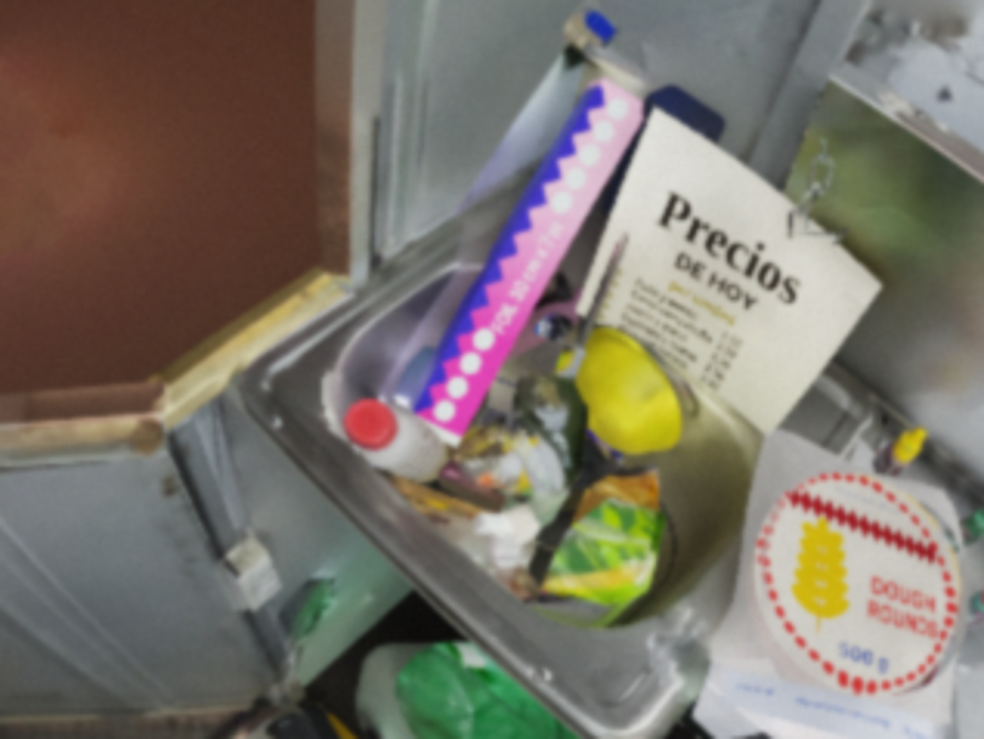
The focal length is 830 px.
The physical width of the cream menu card comes out to 8.1 inches.
Measured from the camera, the cream menu card is 24.6 inches away.
